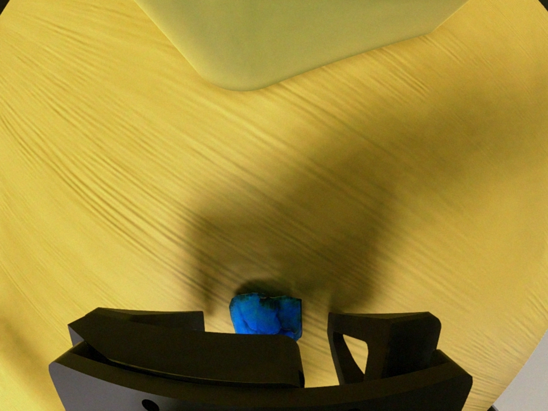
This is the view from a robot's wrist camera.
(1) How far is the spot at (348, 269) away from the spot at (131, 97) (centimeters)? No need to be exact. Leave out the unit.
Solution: 17
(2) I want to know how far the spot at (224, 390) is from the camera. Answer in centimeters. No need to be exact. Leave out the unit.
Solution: 4
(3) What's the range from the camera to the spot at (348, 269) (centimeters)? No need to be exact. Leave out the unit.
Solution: 15
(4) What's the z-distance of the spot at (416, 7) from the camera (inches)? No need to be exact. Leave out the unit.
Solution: 3
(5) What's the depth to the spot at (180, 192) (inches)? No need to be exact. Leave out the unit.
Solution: 6
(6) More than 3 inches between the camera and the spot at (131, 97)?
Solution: yes
